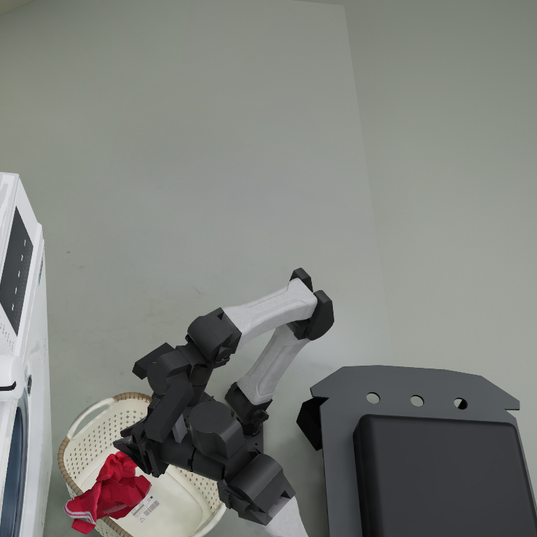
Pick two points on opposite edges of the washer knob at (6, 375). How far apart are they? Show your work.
Real size ≈ 5.3 cm
Edge pixels: (6, 355), (6, 401)
Apparent size = 401 − 355 = 46 px
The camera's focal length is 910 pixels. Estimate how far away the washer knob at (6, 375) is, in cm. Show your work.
Depth = focal length × real size / apparent size = 910 × 5.3 / 46 = 104.8 cm
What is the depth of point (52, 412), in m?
1.959
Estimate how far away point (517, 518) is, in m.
1.608
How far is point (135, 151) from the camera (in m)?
2.501
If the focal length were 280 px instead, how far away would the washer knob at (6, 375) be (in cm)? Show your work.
Depth = focal length × real size / apparent size = 280 × 5.3 / 46 = 32.3 cm
